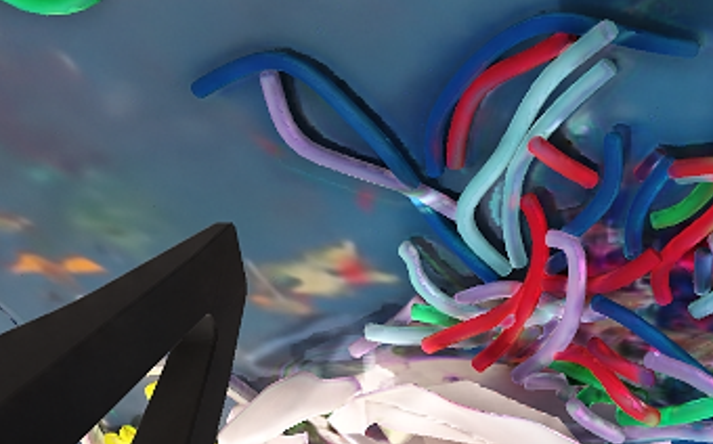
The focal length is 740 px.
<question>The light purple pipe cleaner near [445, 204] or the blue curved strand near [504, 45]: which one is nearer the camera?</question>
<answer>The blue curved strand.</answer>
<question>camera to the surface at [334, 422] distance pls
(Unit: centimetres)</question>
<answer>Around 29.8 cm.</answer>
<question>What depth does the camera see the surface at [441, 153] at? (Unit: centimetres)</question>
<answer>Around 25.1 cm.</answer>
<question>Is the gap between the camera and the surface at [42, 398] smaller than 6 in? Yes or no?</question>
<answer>Yes.</answer>
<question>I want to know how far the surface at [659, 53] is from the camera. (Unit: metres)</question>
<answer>Around 0.213 m.</answer>
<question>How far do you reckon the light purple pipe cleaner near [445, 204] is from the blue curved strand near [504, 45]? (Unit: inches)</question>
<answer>Around 2.5 in.</answer>
